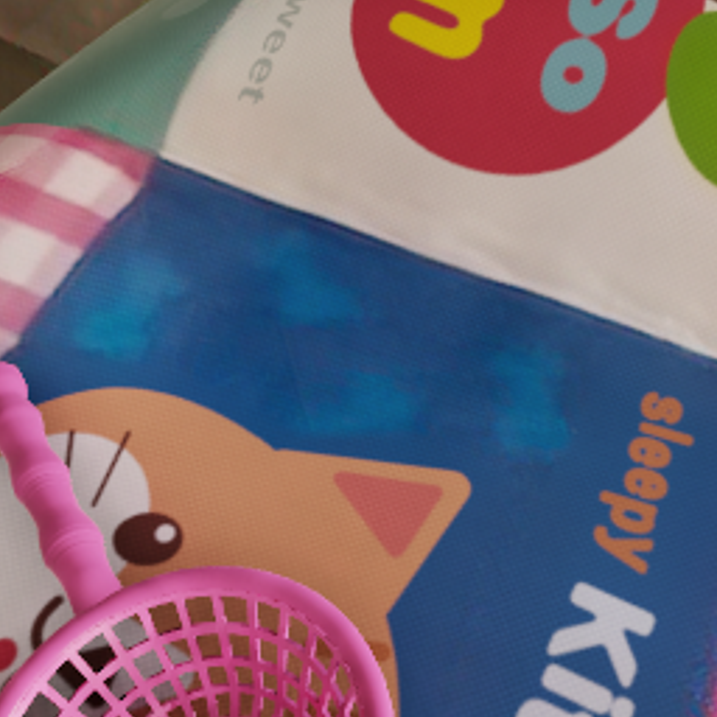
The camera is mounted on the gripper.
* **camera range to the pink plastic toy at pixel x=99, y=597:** 22.4 cm
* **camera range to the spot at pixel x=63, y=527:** 23.4 cm
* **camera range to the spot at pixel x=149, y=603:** 22.3 cm
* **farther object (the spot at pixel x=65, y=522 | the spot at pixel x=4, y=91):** the spot at pixel x=4, y=91
